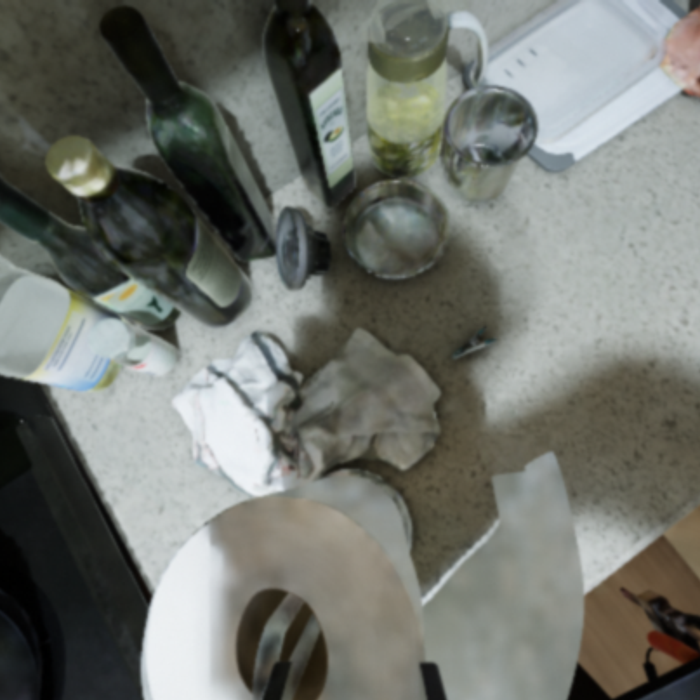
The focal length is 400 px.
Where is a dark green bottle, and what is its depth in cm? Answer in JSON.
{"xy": [240, 216], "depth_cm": 43.0}
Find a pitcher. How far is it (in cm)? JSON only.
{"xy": [416, 132], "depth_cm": 45.5}
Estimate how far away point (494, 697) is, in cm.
21.5
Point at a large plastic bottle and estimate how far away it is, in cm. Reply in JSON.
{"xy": [23, 334], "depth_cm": 37.0}
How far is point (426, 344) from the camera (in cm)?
49.0
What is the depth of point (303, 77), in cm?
35.0
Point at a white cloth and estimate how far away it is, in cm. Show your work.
Position in the image: (271, 450)
Edges: (187, 426), (432, 381)
Size in pixels = sqrt((432 - 187)^2 + (426 - 381)^2) = 249 px
Actual size: about 28.5 cm
Depth = focal length * actual size / size in pixels = 400 * 28.5 / 249 = 45.8 cm
